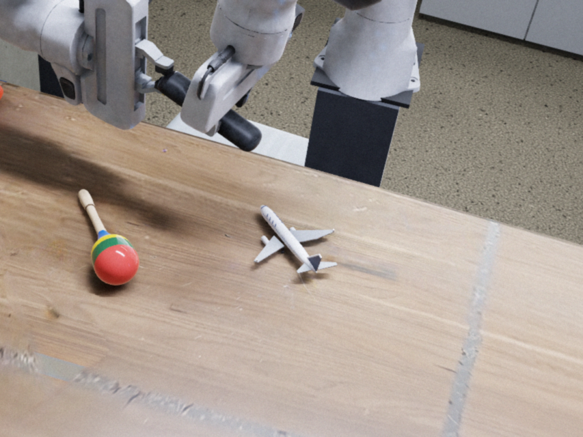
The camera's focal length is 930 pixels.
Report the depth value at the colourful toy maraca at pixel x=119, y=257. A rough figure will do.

114 cm

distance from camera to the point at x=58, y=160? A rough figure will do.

133 cm

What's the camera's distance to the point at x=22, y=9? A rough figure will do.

118 cm

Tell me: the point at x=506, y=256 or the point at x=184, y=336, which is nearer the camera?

the point at x=184, y=336

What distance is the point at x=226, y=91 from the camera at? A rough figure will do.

105 cm

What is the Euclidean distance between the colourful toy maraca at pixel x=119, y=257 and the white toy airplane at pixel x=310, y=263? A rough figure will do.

25 cm

